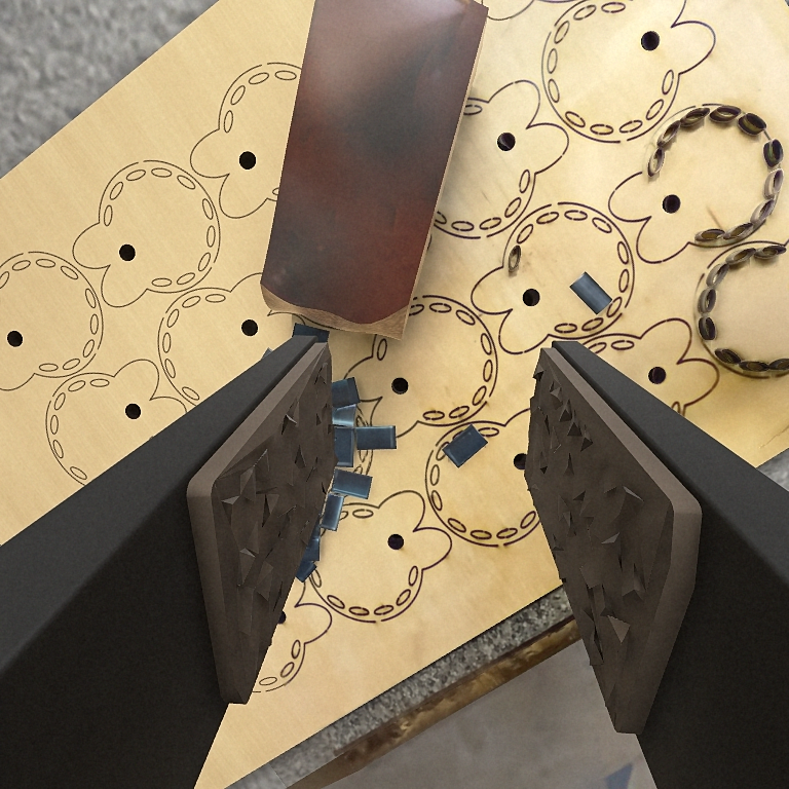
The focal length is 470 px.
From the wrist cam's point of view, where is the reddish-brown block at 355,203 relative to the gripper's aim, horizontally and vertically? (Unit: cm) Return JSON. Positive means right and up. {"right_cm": -3.6, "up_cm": 3.7}
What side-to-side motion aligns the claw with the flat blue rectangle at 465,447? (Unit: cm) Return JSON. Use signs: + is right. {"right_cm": 2.5}
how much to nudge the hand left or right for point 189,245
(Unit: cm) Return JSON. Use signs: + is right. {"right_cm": -15.1}
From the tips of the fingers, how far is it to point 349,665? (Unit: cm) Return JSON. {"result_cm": 29.8}
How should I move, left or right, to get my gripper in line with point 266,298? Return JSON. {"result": "left"}
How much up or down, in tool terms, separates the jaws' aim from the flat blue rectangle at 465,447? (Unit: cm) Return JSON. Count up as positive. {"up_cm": -10.4}
